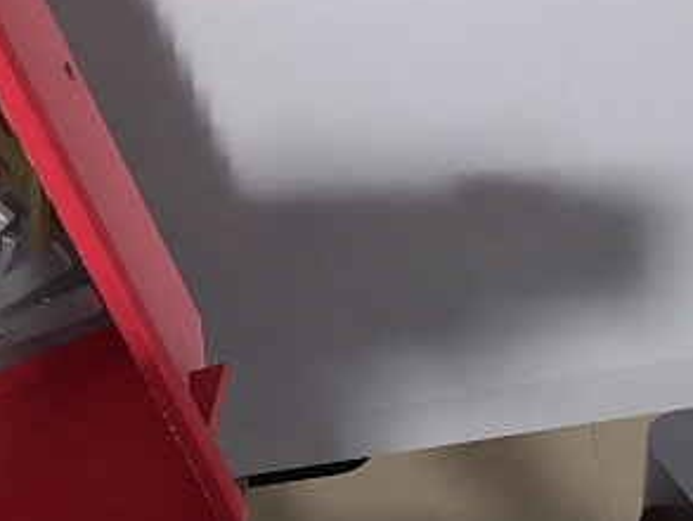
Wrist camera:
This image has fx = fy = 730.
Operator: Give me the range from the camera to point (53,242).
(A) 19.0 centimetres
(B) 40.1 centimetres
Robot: A
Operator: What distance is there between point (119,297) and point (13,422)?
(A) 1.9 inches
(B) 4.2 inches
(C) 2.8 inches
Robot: B
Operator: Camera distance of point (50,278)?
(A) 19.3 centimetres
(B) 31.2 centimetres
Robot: A
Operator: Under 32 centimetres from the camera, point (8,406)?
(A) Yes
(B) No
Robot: A
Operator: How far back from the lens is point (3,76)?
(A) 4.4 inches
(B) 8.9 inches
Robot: A
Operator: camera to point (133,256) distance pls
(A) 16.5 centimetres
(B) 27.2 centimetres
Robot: A
